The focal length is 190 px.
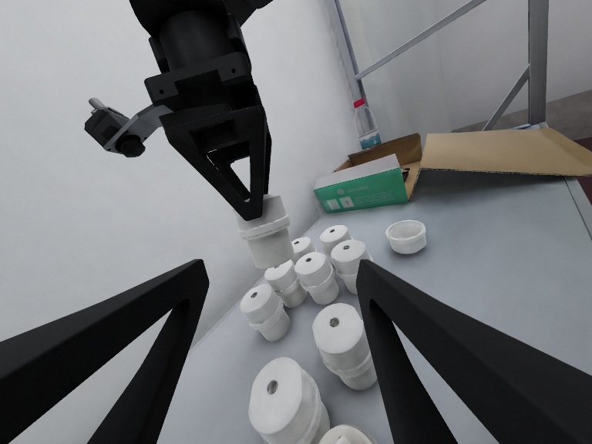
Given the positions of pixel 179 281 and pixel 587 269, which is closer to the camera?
pixel 179 281

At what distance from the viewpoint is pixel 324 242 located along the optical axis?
0.954 feet

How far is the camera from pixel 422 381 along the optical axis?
6.16 inches

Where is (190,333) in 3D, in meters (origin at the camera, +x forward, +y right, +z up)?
(0.068, -0.037, -0.039)

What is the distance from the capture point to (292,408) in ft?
0.415

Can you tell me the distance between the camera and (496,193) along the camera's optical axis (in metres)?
0.307

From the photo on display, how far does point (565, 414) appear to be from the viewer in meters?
0.021

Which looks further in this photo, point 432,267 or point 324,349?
point 432,267

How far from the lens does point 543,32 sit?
380mm

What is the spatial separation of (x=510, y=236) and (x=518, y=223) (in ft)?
0.095

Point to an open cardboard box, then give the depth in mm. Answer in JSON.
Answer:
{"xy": [377, 166], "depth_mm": 389}

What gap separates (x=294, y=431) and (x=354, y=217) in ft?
1.230

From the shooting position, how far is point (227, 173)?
0.653 ft

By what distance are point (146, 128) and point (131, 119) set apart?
15 mm

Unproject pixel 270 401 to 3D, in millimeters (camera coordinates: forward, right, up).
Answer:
(133, -18, -124)

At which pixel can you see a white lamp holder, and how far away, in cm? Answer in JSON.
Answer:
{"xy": [276, 210], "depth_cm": 16.7}

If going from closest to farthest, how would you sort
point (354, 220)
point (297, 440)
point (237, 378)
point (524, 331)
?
point (297, 440), point (524, 331), point (237, 378), point (354, 220)

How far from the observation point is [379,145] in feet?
1.886

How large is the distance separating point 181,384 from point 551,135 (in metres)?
0.764
